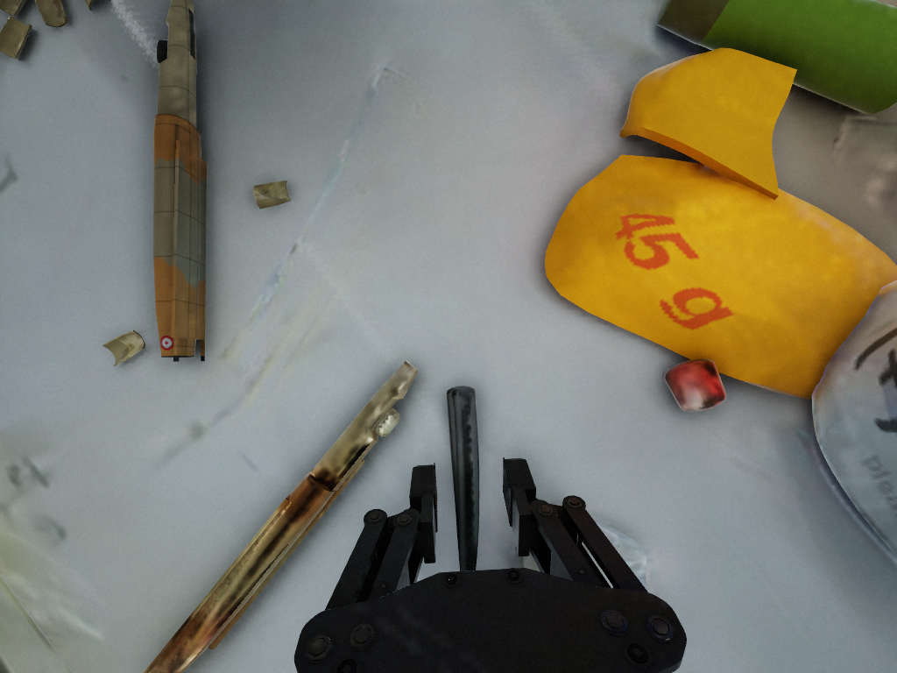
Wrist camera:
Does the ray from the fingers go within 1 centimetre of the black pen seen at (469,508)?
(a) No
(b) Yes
(a)
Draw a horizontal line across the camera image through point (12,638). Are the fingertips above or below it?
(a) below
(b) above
(b)
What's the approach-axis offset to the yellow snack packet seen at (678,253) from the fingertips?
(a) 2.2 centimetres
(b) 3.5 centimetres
(b)
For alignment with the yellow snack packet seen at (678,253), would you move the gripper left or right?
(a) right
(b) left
(a)
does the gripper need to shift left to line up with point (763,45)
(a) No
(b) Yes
(a)
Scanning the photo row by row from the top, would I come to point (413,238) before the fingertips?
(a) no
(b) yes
(b)
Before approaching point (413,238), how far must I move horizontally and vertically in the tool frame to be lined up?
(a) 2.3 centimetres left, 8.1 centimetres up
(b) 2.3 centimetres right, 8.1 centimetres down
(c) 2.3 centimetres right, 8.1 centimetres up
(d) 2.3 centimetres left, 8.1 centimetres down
(a)
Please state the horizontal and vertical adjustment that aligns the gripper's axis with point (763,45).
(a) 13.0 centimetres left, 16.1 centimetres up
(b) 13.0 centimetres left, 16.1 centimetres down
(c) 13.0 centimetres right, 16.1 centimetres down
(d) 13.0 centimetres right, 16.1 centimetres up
(d)
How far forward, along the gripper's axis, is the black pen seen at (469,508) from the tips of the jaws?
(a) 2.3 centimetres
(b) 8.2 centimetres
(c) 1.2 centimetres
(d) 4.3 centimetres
(c)
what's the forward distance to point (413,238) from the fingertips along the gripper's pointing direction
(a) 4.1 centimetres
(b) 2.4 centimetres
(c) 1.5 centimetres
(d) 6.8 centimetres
(d)
